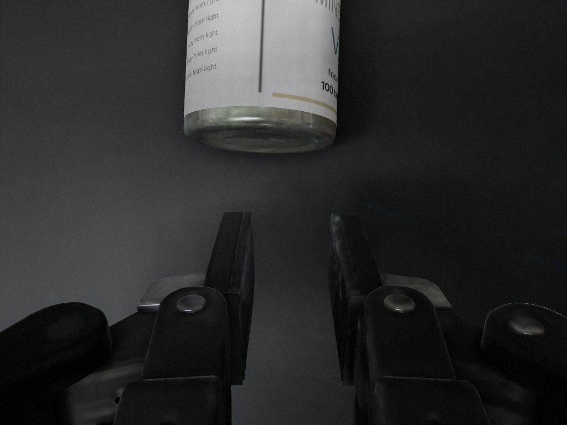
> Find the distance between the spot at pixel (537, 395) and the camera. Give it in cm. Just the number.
7.1
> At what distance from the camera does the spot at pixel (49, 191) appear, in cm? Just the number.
19.4
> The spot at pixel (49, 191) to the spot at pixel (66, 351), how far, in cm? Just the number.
13.9
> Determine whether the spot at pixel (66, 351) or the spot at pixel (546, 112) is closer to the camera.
spot at pixel (66, 351)
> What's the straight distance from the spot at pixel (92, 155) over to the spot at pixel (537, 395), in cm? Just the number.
17.1
